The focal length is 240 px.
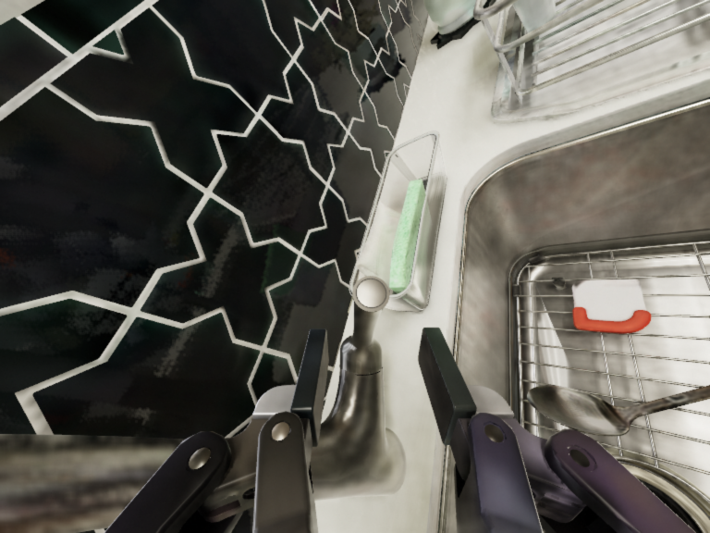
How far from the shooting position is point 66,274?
14.3 centimetres

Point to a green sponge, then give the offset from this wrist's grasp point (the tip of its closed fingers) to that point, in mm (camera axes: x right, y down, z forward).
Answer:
(414, 209), offset (47, -89, 113)

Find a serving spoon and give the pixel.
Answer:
(582, 412)

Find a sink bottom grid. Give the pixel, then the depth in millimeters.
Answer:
(515, 288), 418 millimeters

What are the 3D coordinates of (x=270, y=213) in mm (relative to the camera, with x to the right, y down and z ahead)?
(-89, -56, 250)

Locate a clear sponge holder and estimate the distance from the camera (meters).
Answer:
[419, 154], 0.329 meters

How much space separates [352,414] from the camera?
0.590 feet

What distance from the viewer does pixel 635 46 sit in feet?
0.75

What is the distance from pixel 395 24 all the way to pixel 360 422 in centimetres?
72.2

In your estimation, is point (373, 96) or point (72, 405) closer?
point (72, 405)

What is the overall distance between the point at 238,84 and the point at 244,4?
9.2cm

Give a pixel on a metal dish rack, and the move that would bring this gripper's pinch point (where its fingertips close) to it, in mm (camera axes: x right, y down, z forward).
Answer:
[480,13], offset (114, -283, 122)

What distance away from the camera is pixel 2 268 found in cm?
12.7

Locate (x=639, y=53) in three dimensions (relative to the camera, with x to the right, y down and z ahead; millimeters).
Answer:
(297, -222, 250)

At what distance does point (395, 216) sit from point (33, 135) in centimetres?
28.6

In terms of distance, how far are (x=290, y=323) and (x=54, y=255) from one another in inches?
6.82

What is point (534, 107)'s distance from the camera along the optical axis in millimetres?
297

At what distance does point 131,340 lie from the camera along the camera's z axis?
0.533 ft

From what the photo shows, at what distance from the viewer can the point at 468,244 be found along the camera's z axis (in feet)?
0.98

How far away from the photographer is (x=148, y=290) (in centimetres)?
17.1

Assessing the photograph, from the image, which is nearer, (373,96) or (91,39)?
(91,39)

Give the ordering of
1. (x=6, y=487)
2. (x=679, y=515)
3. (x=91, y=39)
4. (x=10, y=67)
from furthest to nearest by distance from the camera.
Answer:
(x=679, y=515)
(x=91, y=39)
(x=10, y=67)
(x=6, y=487)
